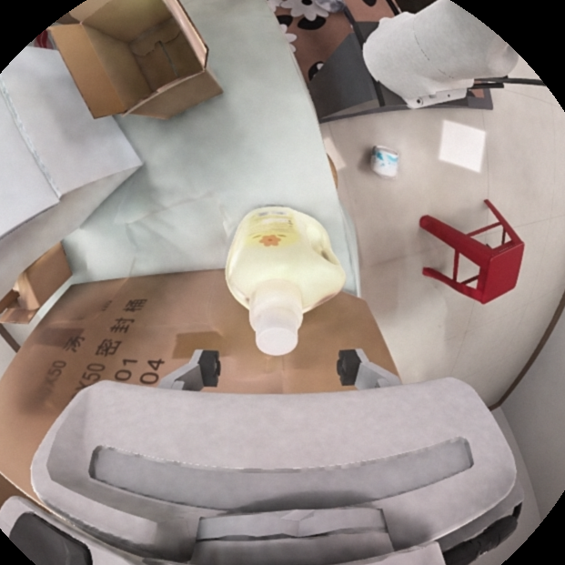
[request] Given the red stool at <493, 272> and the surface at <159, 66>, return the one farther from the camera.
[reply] red stool at <493, 272>
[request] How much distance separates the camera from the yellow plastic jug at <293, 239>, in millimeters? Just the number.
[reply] 307
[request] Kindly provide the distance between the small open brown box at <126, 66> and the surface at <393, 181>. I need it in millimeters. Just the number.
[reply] 965
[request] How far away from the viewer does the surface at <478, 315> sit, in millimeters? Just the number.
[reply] 1345
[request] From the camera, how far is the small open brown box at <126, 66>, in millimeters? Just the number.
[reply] 214
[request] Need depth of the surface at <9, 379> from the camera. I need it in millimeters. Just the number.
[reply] 212
